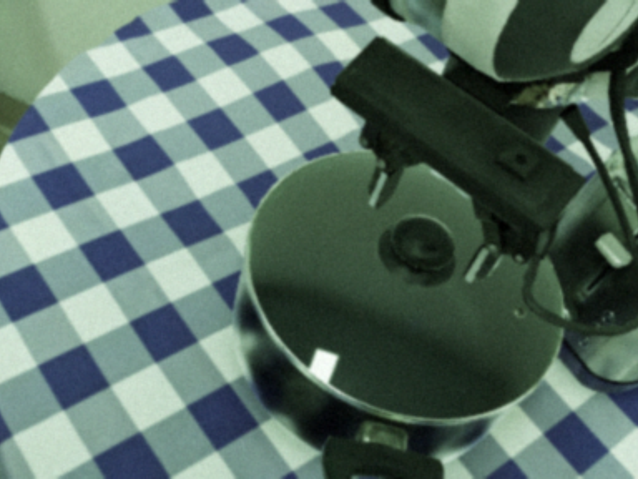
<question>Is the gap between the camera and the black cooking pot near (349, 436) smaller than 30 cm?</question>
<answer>no</answer>
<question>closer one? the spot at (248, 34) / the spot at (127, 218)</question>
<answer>the spot at (127, 218)</answer>
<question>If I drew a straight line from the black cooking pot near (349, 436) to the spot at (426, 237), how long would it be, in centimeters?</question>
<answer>approx. 15.1 cm</answer>
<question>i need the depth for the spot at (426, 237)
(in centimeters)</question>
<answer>approx. 62.7 cm</answer>
